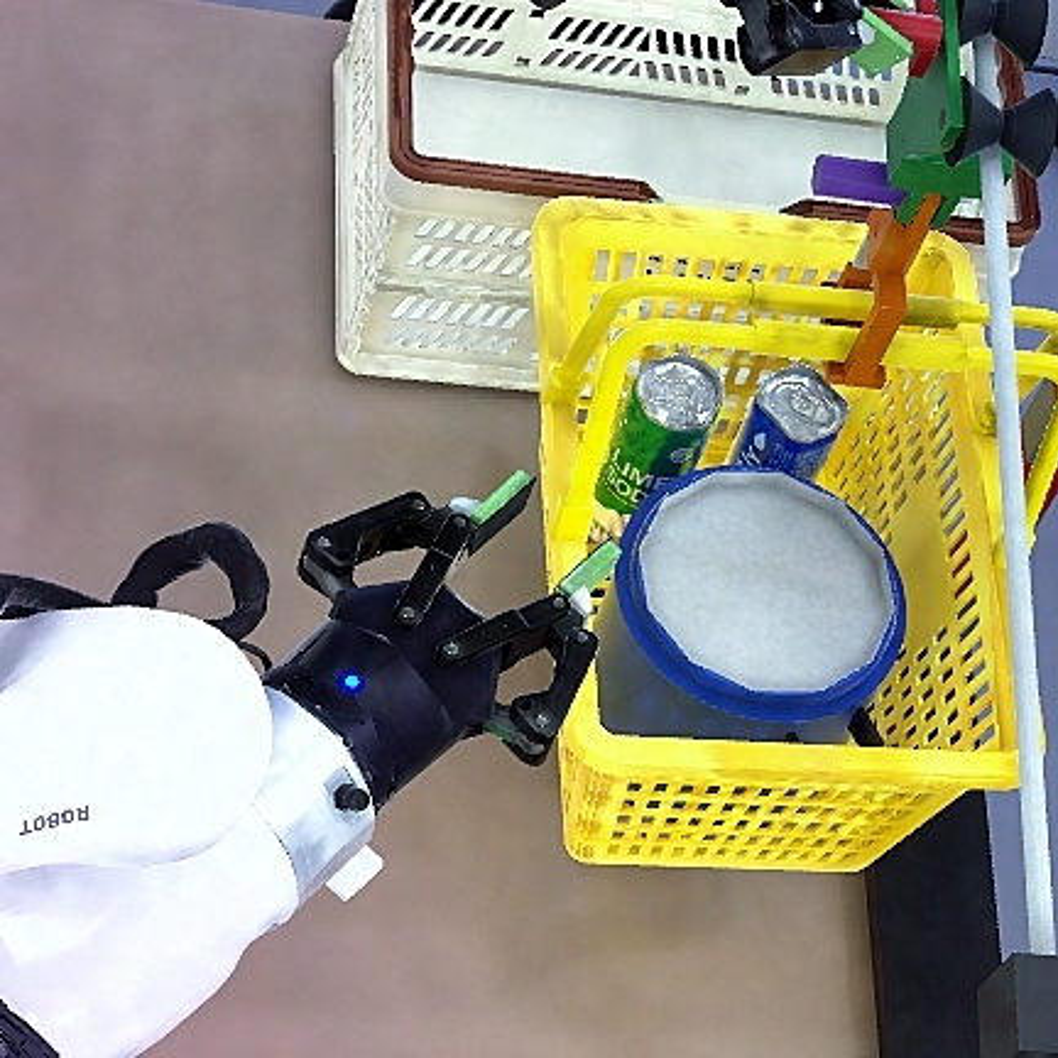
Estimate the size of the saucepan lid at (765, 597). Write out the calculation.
Physical size ≈ 16.2 cm
Edge pixels: (624, 526), (895, 662)
Size in pixels = √((895 − 624)² + (662 − 526)²) = 303 px
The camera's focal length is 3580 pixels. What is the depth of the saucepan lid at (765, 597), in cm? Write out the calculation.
Depth = focal length × physical size / size in pixels = 3580 × 16.2 / 303 = 191.4 cm
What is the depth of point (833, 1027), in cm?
201.6
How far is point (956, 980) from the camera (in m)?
2.04
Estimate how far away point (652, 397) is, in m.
1.96
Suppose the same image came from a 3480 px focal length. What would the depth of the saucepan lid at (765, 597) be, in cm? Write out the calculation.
Depth = focal length × physical size / size in pixels = 3480 × 16.2 / 303 = 186.1 cm
